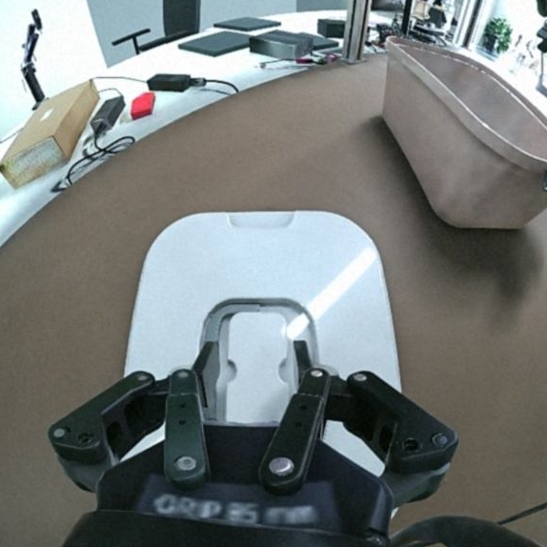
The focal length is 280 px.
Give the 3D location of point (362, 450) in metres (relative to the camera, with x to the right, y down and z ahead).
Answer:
(0.067, 0.135, 0.172)

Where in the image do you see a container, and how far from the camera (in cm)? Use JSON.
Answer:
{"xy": [504, 146], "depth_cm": 15.5}

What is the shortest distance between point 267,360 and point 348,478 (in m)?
0.153

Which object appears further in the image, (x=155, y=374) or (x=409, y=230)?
(x=409, y=230)

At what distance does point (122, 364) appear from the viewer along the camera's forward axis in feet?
0.727

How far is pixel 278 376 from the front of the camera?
20.3 centimetres

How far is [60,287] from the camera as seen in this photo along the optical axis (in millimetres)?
258

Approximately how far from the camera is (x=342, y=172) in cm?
32.8

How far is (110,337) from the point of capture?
0.233 metres

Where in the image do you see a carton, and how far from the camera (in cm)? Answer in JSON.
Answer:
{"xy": [34, 150], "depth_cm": 32.9}

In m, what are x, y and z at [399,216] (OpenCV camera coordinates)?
(0.148, -0.066, 0.295)

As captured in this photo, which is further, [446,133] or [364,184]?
[364,184]

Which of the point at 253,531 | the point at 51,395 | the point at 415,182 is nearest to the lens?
the point at 253,531

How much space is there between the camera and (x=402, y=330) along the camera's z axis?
23.4cm

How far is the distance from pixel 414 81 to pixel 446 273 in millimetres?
240

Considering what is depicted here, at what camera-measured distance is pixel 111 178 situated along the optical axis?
0.338m

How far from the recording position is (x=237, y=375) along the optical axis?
0.203m

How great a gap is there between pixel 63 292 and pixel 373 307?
0.332 m

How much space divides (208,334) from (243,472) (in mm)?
164
